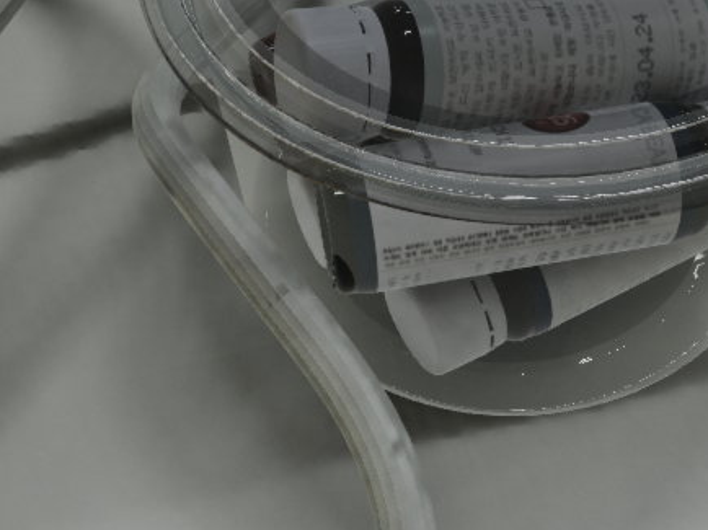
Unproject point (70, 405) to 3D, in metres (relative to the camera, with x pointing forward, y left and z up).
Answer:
(0.229, 0.053, -0.026)

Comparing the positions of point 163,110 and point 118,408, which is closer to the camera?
point 163,110

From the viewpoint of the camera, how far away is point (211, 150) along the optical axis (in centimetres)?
26.3

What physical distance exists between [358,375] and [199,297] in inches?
2.91

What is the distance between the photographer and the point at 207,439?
8.79 inches

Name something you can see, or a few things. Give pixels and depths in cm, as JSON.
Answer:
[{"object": "clear plastic container", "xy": [681, 269], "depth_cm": 18.6}]

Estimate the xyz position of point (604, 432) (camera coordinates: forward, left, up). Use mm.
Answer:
(221, -45, -30)

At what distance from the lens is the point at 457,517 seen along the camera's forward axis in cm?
21.2

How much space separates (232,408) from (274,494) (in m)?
0.020

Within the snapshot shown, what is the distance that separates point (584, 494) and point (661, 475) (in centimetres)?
1.4

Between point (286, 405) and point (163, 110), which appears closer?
point (163, 110)

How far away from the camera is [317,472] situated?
219 millimetres

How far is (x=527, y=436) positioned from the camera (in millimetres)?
221

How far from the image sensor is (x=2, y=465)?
0.222 m

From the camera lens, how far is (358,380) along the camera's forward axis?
0.175 metres

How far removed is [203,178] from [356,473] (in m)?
0.063

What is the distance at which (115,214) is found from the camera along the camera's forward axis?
10.02 inches
